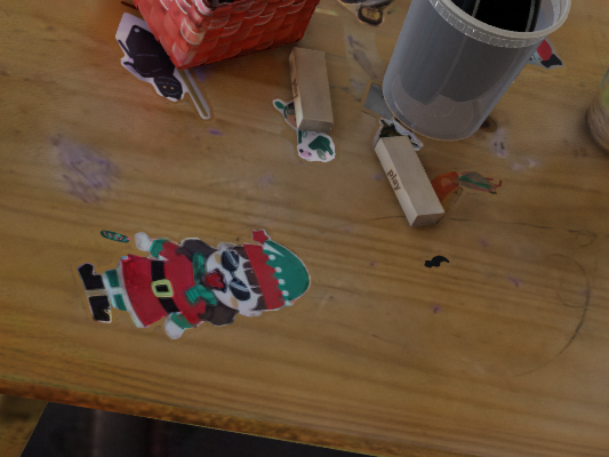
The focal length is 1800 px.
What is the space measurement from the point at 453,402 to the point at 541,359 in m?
0.089

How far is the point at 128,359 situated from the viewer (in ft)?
3.908

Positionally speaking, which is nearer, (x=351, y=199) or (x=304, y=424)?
(x=304, y=424)

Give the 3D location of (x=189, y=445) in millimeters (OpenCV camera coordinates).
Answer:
(-116, 218, 1811)

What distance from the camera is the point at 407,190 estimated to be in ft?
4.418

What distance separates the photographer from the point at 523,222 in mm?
1385

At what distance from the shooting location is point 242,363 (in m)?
1.218

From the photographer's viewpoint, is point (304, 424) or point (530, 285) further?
point (530, 285)

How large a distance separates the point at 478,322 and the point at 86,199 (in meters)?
0.296

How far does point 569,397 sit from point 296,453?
23.57 inches

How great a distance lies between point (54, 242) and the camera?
1.231 m

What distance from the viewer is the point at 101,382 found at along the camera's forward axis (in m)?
1.173

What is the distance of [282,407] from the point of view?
47.51 inches

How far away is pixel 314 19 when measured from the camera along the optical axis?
145.2 cm

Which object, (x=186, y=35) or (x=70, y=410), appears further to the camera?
(x=70, y=410)

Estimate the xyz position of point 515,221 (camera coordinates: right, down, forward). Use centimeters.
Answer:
(16.2, -0.6, 138.3)

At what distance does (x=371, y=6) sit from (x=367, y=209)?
0.221 metres
